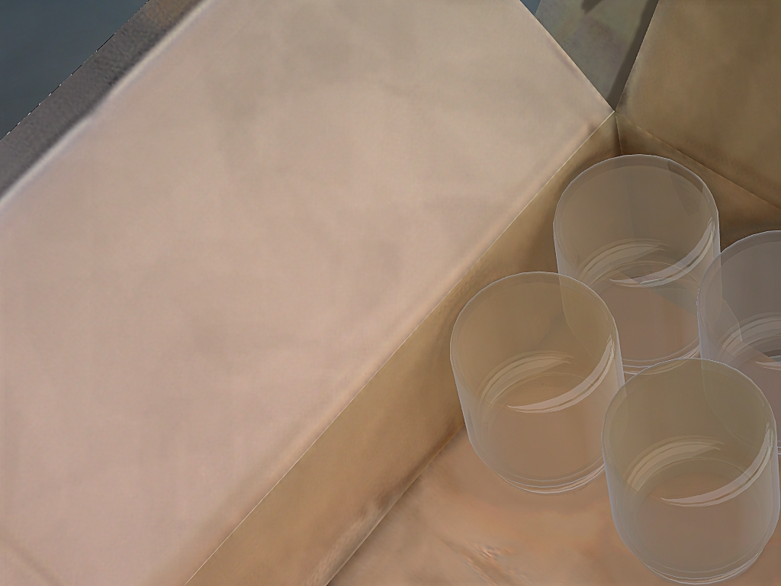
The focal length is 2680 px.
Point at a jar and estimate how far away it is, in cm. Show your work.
Pixel: (521, 333)
Edges: (517, 273), (568, 493)
Size in pixels = sqrt((568 - 517)**2 + (493 - 273)**2) = 226 px
Actual size ~ 8.6 cm
Depth = focal length * actual size / size in pixels = 2680 * 8.6 / 226 = 102.0 cm
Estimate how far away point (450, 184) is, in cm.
95.9
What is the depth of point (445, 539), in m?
0.982
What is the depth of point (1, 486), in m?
0.881
